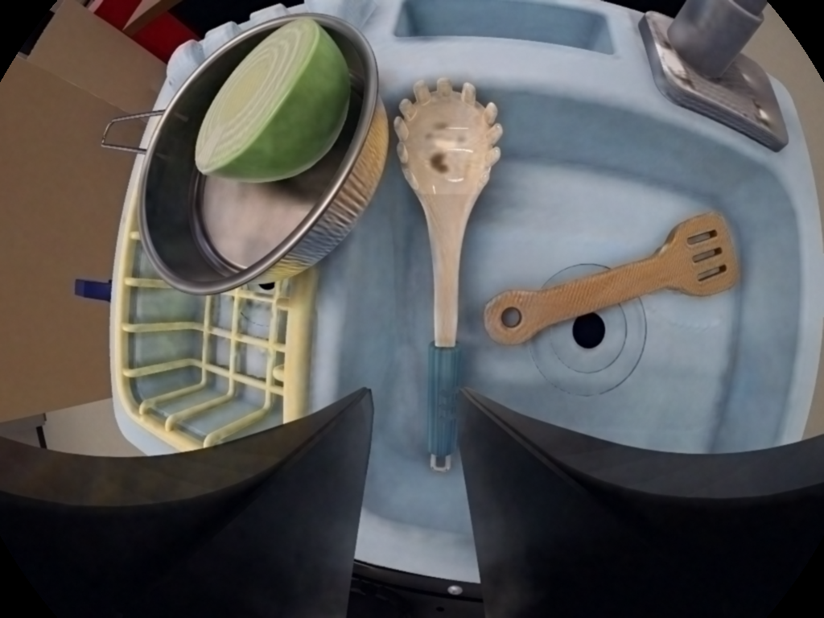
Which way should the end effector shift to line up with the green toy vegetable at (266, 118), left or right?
Left
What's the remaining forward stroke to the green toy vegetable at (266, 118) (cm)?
Approx. 1.0 cm
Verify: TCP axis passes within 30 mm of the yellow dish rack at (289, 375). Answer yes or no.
No
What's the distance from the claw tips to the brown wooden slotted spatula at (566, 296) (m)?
Approx. 0.088 m
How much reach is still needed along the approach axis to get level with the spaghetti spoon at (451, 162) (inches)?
Approx. 2.7 in
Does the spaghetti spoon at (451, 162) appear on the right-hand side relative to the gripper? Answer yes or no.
Yes
